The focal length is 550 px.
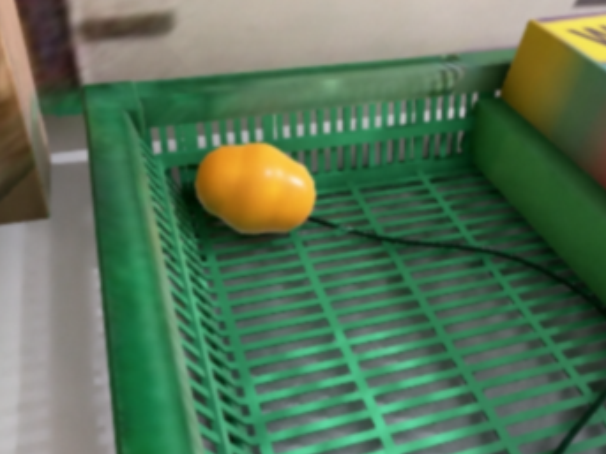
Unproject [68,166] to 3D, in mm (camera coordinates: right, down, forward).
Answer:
(-117, -30, 268)

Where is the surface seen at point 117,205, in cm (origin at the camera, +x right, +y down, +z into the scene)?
(-6.1, -0.7, 17.8)

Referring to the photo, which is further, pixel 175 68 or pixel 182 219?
pixel 175 68

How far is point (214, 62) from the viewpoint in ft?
0.890

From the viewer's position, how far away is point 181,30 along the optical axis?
0.255 m

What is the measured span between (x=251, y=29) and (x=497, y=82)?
124mm

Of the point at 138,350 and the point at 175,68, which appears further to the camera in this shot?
the point at 175,68

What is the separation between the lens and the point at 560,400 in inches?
8.00

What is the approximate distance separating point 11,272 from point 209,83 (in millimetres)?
114

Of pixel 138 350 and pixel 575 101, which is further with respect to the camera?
pixel 575 101

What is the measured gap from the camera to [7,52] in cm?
18.9

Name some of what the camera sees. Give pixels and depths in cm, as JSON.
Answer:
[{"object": "green plastic tray", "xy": [136, 371], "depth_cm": 13.6}]

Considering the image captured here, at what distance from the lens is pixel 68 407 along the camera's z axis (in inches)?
7.05

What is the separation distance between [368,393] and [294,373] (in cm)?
2.6

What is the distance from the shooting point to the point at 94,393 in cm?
18.4

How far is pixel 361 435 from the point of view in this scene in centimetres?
17.8

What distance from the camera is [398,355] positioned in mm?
209

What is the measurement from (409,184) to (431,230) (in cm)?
4.0
